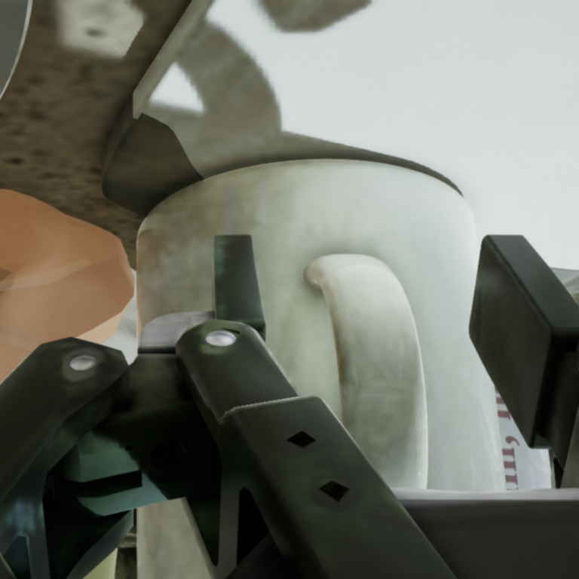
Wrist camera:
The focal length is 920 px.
**Figure out if the end effector must move up or down in its own image frame to point at pixel (153,105).**
Up, in the image.

**To line the hand up with pixel (47,56), how far left or right, and how far up or down (millimeters)?**
62mm left and 31mm up, roughly.

**Relative to where the hand is now, is pixel (173,251) left or right?**
Left.

**Right or left: which way to slide the gripper toward pixel (153,105)?**
I'm going with left.

**Please estimate how far pixel (47,56) lies ahead of the gripper tips along its pointing axis. I need it in millimeters.**
43mm or so.

